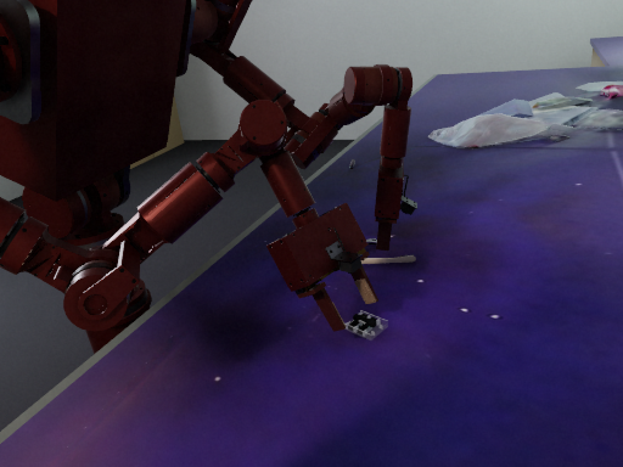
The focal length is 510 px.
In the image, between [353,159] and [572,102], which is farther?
[572,102]

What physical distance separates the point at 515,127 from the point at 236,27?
0.915 metres

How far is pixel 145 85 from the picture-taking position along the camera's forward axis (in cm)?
85.1

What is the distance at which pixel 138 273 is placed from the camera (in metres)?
0.590

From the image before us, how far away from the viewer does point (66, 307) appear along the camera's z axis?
55.3cm

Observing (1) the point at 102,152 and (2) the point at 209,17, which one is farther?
(2) the point at 209,17

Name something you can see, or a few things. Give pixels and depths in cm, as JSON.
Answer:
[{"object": "clear parts box", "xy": [368, 332], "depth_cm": 77.4}, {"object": "white toothbrush", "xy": [408, 259], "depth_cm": 95.4}, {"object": "white plastic bag", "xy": [489, 135], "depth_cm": 156.4}, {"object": "plastic sheet", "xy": [609, 116], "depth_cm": 161.7}, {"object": "greenish packet", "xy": [542, 106], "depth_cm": 182.2}]

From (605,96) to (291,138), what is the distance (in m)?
1.477

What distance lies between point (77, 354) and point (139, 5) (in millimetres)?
1741

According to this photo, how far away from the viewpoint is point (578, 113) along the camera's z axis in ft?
5.689

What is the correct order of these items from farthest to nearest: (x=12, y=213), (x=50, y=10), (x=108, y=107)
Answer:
(x=108, y=107)
(x=50, y=10)
(x=12, y=213)

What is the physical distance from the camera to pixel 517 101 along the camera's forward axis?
1.907 meters

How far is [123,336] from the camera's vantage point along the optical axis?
0.837 m

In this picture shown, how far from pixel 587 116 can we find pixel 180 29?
1403 millimetres

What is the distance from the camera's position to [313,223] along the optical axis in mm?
722

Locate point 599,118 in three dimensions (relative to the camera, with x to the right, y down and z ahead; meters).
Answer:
(0.912, -0.365, 1.627)

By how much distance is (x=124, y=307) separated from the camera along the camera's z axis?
1.876 ft

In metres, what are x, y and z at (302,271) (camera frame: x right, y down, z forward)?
(-0.012, 0.051, 0.685)
